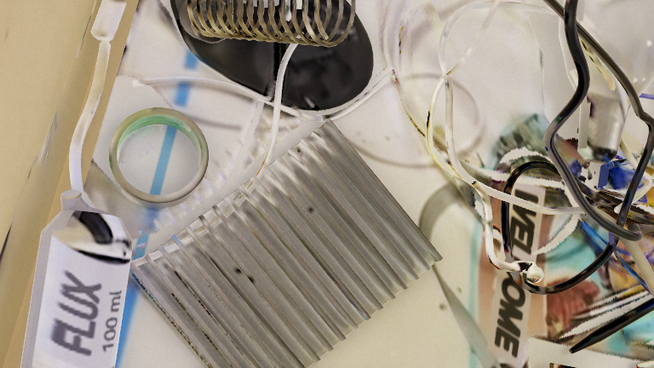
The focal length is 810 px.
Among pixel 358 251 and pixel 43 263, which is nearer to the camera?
pixel 43 263

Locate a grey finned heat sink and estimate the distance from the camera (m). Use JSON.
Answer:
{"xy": [321, 215], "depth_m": 0.410}

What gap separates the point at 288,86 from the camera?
1.376ft

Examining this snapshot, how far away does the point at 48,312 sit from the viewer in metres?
0.35

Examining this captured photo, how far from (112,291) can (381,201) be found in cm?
14.4

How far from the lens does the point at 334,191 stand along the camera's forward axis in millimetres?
415

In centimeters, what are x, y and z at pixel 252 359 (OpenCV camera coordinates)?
(-3.6, 8.5, 38.9)

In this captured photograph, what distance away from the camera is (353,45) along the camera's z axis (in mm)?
431

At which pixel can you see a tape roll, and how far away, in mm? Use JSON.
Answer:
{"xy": [155, 200], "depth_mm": 380}

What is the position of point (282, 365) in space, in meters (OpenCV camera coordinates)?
(-0.022, 0.088, 0.391)

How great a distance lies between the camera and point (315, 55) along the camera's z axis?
425 millimetres

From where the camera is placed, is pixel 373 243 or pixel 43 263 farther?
pixel 373 243

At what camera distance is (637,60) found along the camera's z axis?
41.4 centimetres

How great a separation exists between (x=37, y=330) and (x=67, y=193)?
6.2cm

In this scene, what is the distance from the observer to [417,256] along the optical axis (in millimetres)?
413

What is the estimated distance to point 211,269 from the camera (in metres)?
0.40

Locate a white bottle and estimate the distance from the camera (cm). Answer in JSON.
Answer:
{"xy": [65, 291], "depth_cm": 34.6}

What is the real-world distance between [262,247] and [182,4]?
0.427 feet

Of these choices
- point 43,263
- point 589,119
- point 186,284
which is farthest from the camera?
point 589,119

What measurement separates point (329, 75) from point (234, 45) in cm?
5.2
